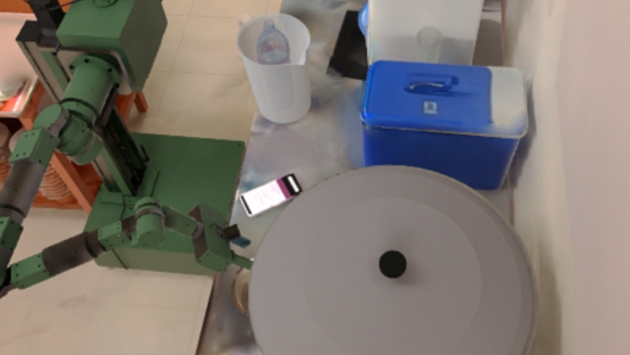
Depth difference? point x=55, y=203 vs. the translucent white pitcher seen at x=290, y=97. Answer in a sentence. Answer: The depth of point x=55, y=203 minus the depth of the translucent white pitcher seen at x=290, y=97 comes out to 77 cm.
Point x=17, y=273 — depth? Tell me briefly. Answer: Along the camera's viewing axis, point x=17, y=273 is 131 cm out.
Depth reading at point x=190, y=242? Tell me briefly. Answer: The distance from the camera to point x=190, y=242 is 233 cm.
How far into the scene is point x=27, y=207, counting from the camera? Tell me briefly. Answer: Judging by eye, point x=27, y=207 is 137 cm from the camera.
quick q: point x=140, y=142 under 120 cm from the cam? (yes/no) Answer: no
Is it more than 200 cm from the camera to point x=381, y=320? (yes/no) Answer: no
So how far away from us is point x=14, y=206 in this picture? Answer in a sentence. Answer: The distance between the camera and point x=14, y=206 comes out to 135 cm.
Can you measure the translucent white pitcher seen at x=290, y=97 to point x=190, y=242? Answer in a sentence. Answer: The straight-line distance between the translucent white pitcher seen at x=290, y=97 and point x=190, y=242 is 82 cm.
